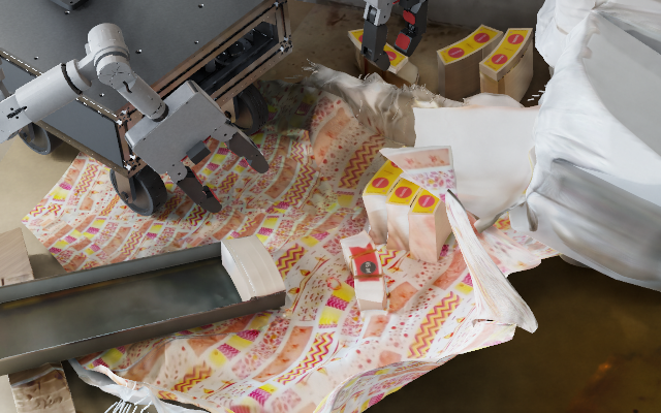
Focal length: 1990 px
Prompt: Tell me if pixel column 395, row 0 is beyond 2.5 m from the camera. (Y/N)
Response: Y

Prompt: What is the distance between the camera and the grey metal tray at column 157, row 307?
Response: 4.12 m

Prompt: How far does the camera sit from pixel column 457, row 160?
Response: 4.16 m

